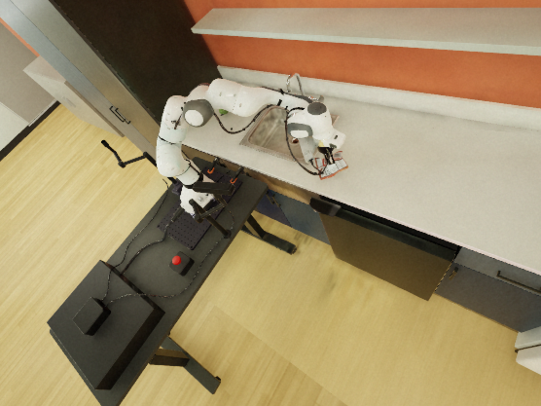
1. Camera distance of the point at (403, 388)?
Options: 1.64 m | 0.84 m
1.64 m
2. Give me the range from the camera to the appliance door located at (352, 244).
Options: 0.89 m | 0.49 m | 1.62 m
1.62 m
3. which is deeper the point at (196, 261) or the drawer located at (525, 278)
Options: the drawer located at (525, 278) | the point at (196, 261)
the point at (196, 261)
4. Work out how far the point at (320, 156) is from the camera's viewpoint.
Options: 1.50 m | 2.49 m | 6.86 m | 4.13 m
1.50 m
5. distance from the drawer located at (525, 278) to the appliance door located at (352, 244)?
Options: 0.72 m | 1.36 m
0.72 m
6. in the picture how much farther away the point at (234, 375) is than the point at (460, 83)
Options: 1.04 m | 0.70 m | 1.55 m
0.70 m
